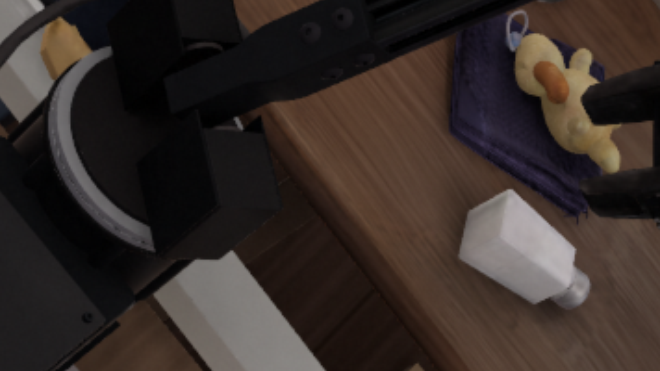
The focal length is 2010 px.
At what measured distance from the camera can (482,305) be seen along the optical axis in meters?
1.061

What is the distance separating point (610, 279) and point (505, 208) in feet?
0.372

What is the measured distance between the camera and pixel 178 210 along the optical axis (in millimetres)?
782

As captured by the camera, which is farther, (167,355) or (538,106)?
(538,106)

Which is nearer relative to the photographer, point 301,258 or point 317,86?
point 317,86

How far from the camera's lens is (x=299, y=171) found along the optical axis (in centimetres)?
102.7

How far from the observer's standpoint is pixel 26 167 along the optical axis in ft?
2.704

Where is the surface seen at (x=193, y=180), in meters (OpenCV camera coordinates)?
(-0.052, -0.002, 0.775)

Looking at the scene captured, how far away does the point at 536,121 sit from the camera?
1140 millimetres

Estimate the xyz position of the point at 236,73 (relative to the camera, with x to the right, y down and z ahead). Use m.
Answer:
(-0.036, -0.043, 0.779)

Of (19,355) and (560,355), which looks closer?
(19,355)

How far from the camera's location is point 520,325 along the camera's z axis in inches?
42.20

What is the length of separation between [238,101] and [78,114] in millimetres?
66

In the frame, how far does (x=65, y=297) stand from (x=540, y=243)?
33.9 cm

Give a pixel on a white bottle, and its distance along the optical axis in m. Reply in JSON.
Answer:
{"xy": [512, 243], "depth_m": 1.046}

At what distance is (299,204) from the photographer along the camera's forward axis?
1537mm

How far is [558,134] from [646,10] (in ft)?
0.596

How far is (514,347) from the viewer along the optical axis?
106.2cm
